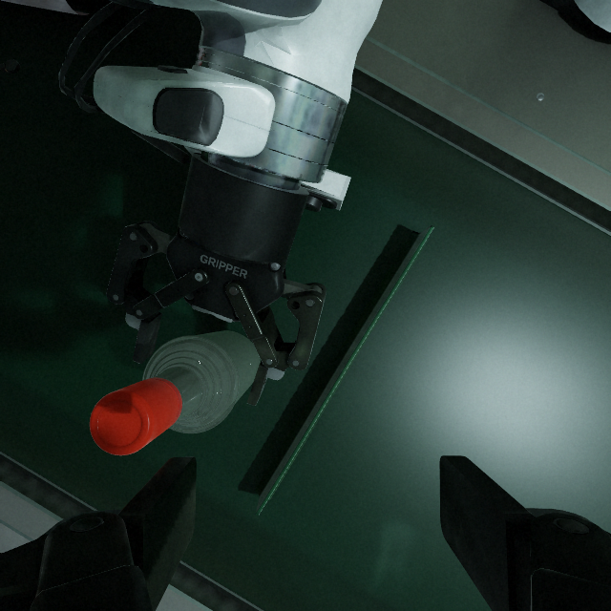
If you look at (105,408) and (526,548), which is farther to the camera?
(105,408)

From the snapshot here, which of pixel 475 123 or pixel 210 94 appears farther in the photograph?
pixel 475 123

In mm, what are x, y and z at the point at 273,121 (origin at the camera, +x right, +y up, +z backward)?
(-16, 92, -196)

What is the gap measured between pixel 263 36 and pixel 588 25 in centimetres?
41.8

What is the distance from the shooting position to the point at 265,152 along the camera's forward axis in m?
0.202

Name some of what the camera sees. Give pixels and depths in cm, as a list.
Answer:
- red cylinder [136, 420]: 17.5 cm
- clear bottle [200, 392]: 24.9 cm

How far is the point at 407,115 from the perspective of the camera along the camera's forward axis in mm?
416

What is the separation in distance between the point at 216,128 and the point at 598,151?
1.350 feet

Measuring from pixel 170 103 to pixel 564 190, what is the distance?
1.270 feet

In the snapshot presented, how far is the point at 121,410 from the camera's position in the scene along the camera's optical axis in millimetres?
175

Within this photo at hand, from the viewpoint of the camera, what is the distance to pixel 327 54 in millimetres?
194

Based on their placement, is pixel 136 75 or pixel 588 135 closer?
pixel 136 75

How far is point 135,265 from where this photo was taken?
0.274 meters

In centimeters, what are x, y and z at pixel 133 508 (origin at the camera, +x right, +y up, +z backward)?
(-3.4, -4.0, -7.7)

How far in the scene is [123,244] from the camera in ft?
0.858

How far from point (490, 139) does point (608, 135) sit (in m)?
0.131

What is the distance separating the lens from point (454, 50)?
406 millimetres

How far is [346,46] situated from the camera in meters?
0.199
